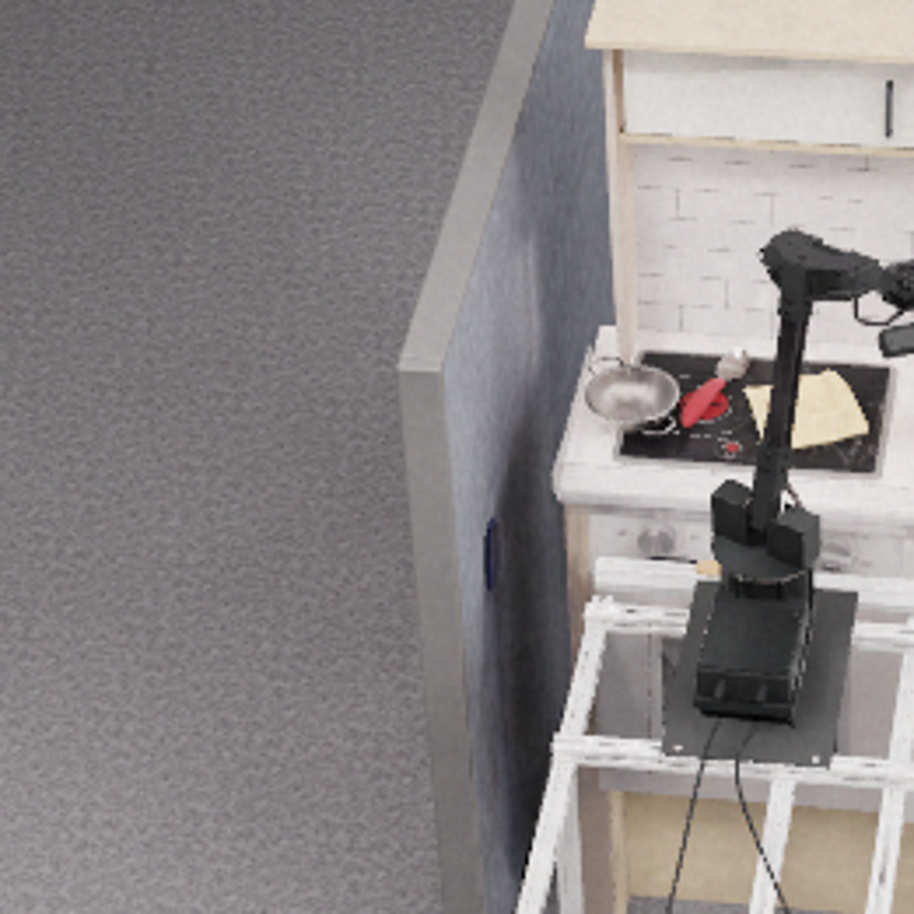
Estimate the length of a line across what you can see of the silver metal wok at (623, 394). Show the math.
True size ≈ 9.9 cm
Edge pixels: (585, 389), (678, 402)
Size in the image = √((678 − 585)² + (402 − 389)²) = 94 px
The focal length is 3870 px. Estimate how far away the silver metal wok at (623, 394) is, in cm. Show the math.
Depth = focal length × true size ÷ size in the image = 3870 × 9.9 ÷ 94 = 407.6 cm
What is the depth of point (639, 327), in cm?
415.9
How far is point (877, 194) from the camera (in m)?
3.997
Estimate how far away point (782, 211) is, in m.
4.031
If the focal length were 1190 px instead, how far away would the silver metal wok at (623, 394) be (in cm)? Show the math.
Depth = focal length × true size ÷ size in the image = 1190 × 9.9 ÷ 94 = 125.3 cm
